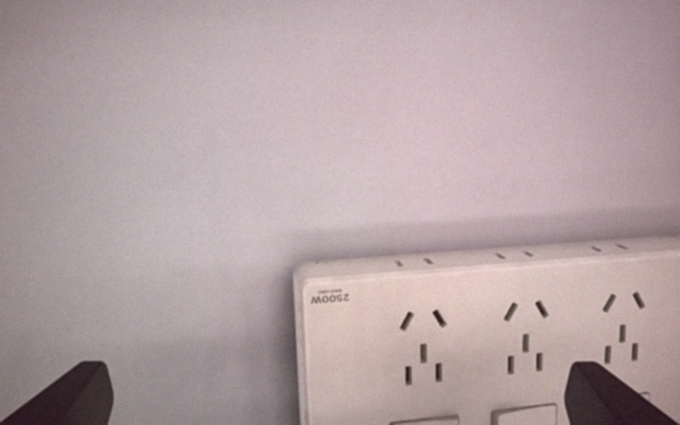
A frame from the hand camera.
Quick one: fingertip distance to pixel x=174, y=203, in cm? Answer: The gap is 14.2 centimetres.
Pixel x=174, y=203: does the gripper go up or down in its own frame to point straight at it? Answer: For pointing at pixel x=174, y=203, the required vertical shift in the gripper's own frame is down.
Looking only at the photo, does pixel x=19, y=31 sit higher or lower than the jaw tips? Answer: Pixel x=19, y=31 is higher in the photo.
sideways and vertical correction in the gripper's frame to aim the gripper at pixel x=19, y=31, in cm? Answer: Move 11.7 centimetres to the left and 4.0 centimetres up.
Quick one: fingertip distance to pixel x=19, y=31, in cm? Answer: The gap is 18.4 centimetres.
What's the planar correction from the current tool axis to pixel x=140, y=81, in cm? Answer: In the gripper's own frame, pointing the fingers straight at pixel x=140, y=81 calls for a shift of 7.6 centimetres to the left and 2.2 centimetres up.
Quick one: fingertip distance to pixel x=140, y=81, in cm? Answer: The gap is 15.8 centimetres.
